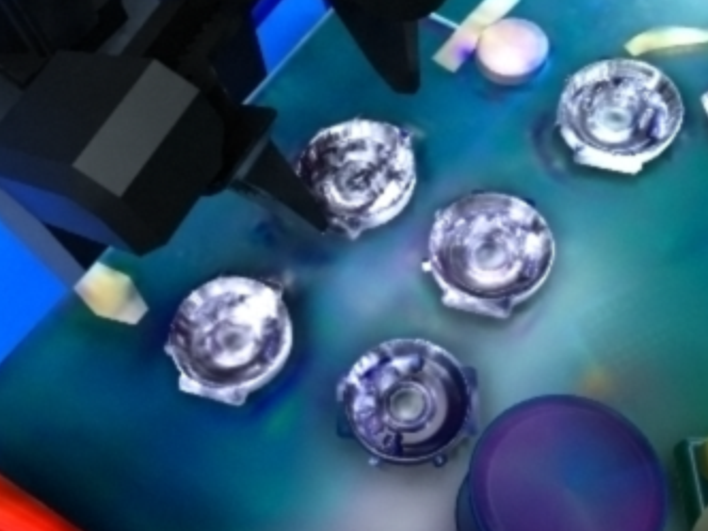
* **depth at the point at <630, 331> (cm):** 28
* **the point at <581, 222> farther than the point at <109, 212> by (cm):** 12
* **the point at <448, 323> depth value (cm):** 28
